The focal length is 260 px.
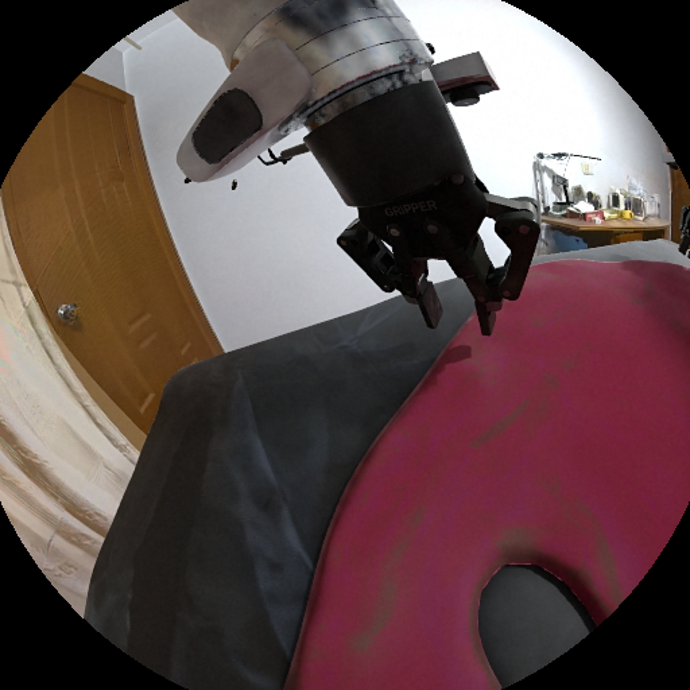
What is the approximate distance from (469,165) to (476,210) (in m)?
0.024

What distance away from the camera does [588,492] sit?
0.073 metres

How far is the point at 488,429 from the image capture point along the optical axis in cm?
13.1

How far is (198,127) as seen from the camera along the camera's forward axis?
66 mm

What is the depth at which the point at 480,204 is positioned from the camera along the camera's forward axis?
102mm

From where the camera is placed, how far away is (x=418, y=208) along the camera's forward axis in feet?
0.406

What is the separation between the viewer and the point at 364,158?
88 millimetres

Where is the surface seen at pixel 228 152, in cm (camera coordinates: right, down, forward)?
(-4.7, -7.7, 7.7)

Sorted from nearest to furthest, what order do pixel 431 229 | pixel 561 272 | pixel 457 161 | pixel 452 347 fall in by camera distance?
pixel 457 161, pixel 431 229, pixel 452 347, pixel 561 272

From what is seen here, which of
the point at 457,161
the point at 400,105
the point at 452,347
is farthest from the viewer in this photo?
the point at 452,347

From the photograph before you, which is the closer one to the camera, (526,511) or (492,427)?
(526,511)

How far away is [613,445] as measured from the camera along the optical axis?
8.3 cm

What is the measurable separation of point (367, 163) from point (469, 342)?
0.168 m

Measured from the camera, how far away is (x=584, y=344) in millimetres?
153

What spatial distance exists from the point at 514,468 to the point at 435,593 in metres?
0.073

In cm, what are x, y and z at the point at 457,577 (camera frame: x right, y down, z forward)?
(4.7, 9.7, 7.1)

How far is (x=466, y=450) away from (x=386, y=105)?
168 mm

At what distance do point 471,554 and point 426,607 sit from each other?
0.030 m

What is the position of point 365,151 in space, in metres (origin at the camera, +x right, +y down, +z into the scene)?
(0.008, -0.078, 0.085)

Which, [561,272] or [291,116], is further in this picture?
[561,272]

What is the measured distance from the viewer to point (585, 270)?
25.4cm

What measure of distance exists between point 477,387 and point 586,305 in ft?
0.606

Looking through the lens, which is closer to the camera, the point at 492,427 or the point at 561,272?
the point at 492,427
